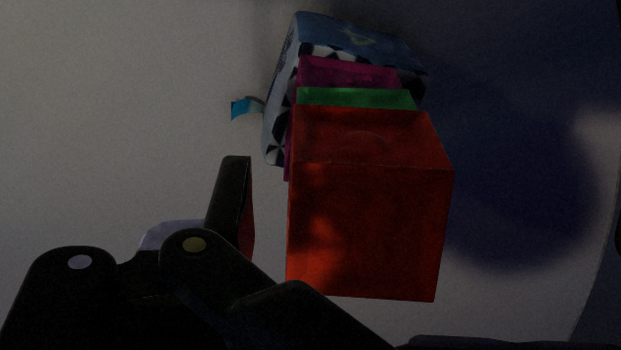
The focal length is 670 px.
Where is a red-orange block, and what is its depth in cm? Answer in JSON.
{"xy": [391, 239], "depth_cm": 23.5}
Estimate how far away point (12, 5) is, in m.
0.456
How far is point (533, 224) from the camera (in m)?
0.501
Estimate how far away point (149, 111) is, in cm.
48.2
